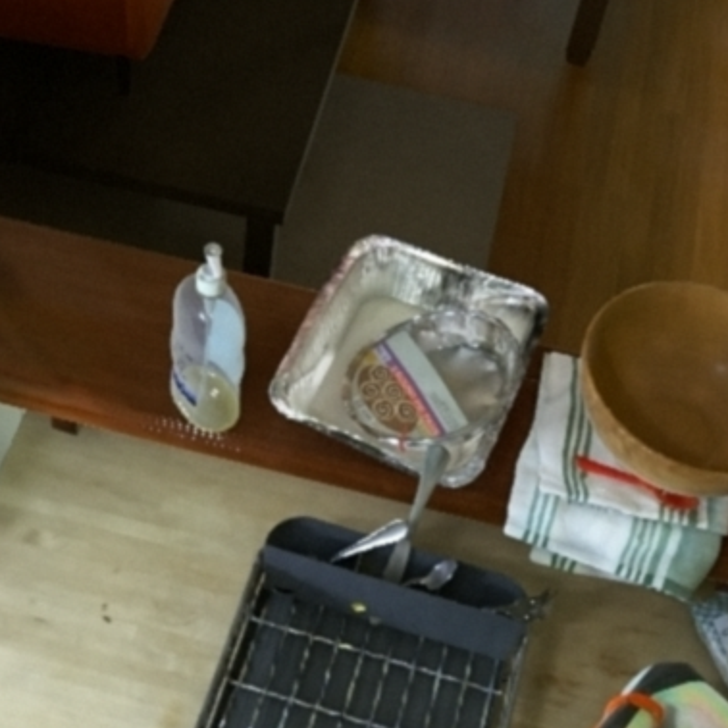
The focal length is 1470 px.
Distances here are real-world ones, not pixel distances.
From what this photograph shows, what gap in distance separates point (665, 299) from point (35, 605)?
32.71 inches

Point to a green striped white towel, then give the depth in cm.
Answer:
[665, 547], 169.2 cm

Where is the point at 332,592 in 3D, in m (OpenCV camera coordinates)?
(-0.036, 0.260, 1.670)

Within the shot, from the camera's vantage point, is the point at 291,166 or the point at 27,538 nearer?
the point at 27,538

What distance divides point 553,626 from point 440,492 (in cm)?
23.7

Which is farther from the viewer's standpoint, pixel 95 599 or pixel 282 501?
pixel 282 501

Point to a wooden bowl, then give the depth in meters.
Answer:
(719, 363), 1.804 meters

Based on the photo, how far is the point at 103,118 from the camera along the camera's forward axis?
303.4 cm

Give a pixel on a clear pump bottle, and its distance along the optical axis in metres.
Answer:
(205, 322), 1.570 metres

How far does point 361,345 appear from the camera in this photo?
181.8 cm

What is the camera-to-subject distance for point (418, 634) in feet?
5.554

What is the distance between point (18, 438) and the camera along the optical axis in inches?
73.33

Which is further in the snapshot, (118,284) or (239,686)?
(118,284)

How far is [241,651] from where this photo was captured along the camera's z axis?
1676mm

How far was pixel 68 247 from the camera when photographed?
186.0cm

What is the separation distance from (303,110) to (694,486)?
1715mm

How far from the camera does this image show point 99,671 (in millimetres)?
1674

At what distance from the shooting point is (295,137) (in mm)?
3067

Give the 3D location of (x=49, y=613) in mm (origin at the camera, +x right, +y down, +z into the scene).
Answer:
(-372, 294, 1712)

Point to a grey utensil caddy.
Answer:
(355, 580)

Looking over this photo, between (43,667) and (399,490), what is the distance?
460 millimetres
